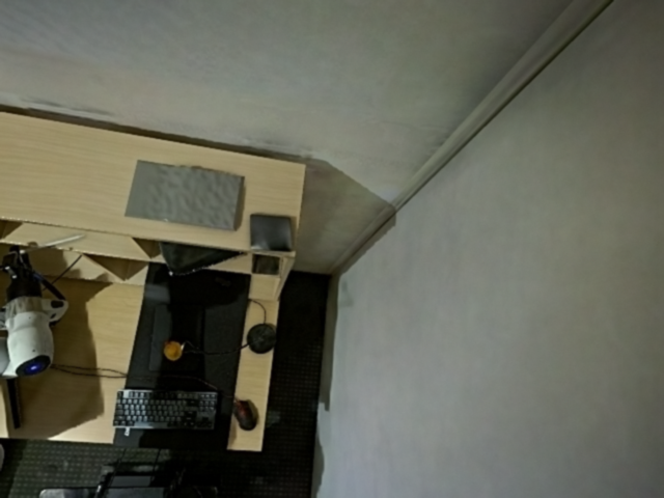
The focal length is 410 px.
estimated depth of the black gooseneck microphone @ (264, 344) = 165 cm
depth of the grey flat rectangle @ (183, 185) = 99 cm
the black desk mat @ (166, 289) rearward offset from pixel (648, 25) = 111 cm
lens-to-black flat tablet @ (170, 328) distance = 161 cm
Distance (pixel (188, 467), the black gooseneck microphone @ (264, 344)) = 105 cm
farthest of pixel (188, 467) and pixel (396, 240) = pixel (188, 467)
